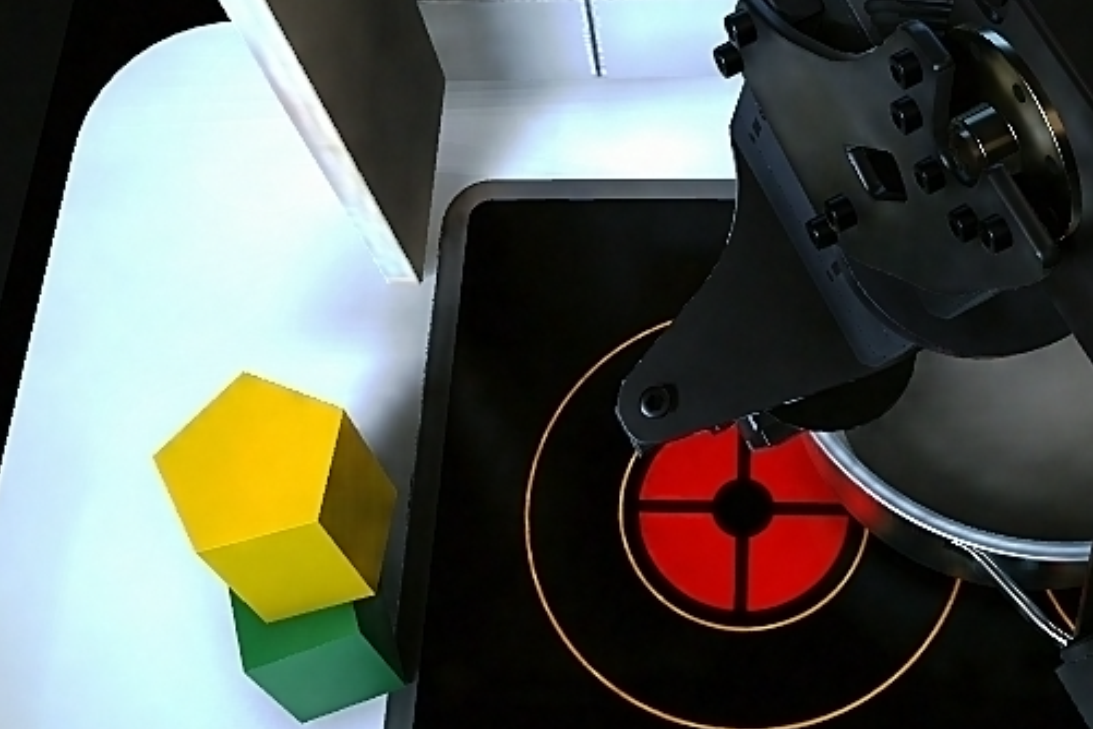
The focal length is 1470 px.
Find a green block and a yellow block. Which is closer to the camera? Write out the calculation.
Green block: at (310, 684), depth ≈ 33.0 cm
Yellow block: at (297, 494), depth ≈ 28.9 cm
Comparison: 28.9 < 33.0
Answer: yellow block
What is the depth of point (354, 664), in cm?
32.8
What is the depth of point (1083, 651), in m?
0.111
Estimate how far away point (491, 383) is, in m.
0.379
